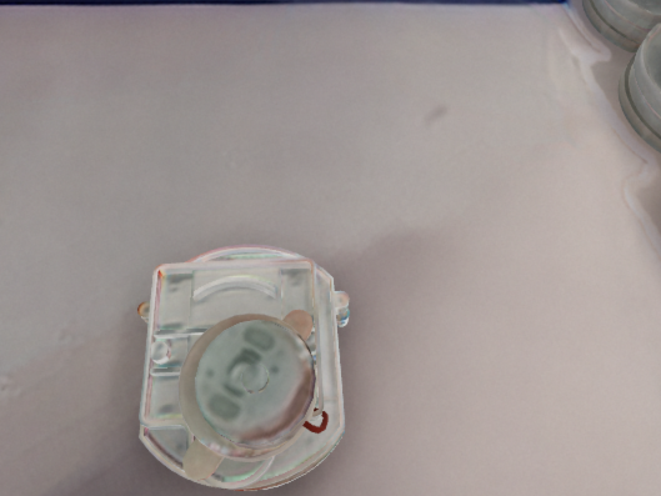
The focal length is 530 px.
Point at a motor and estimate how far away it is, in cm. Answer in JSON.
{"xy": [255, 362], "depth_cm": 11.0}
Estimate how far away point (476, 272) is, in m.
0.20
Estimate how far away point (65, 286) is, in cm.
19.8
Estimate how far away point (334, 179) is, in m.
0.22
